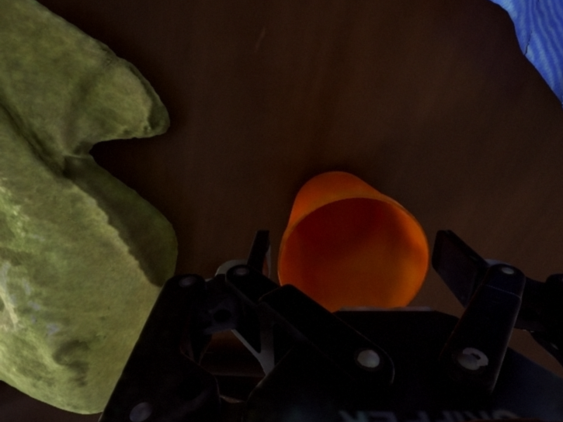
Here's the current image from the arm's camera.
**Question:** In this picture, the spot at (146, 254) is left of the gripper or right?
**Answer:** left

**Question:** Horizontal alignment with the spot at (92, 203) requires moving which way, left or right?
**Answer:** left

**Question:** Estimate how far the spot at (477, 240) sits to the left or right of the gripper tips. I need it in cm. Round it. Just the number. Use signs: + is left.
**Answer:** -12

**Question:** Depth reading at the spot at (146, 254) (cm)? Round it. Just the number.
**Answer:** 20

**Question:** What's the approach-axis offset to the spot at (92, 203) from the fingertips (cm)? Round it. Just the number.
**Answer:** 1

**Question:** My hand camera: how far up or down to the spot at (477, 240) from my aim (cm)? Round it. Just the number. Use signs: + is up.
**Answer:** -4

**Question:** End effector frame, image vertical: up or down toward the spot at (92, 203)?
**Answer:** up

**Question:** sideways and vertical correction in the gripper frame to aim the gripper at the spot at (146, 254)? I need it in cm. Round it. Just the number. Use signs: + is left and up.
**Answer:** [13, -2]

